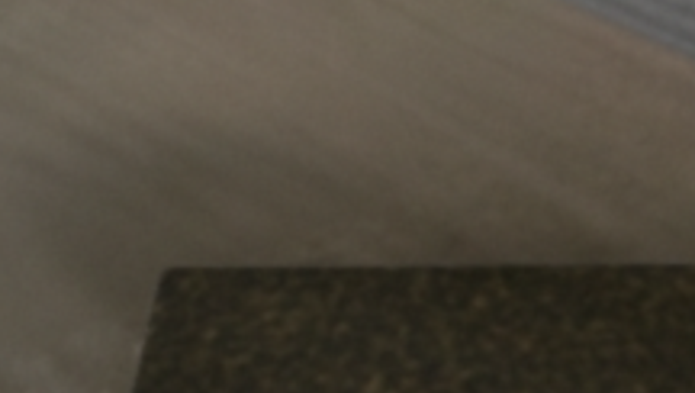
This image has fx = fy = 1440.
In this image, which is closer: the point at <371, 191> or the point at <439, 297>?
The point at <439, 297>

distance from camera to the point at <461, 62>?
About 23.1 centimetres

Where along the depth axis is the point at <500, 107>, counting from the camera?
About 22.3 centimetres

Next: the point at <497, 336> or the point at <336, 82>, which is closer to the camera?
The point at <497, 336>

